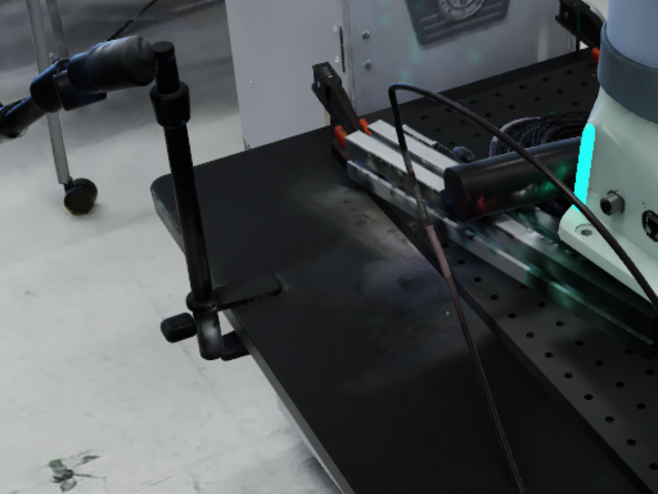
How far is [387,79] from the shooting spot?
1.363 metres

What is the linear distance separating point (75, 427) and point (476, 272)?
109.7cm

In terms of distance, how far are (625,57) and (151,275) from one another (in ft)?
4.855

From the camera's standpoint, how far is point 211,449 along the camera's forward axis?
6.522 feet

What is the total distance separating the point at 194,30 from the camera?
118.13 inches

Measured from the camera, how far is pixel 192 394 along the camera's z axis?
6.836ft

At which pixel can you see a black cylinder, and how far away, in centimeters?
[486, 188], 104.9 centimeters

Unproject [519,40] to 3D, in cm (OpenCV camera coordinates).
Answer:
(19.0, -20.6, 141.9)

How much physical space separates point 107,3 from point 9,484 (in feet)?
4.748

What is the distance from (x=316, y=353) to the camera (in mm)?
1044

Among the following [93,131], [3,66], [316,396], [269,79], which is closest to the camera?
[316,396]

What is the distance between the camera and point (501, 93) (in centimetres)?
129.6

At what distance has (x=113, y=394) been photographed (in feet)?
6.881

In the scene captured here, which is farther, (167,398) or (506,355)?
(167,398)

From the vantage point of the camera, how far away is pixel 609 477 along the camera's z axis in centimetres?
92.0

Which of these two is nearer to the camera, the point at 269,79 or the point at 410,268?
the point at 410,268

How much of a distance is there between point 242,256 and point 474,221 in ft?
0.633

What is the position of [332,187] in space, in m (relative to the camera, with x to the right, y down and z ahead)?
(0.003, -0.051, 1.217)
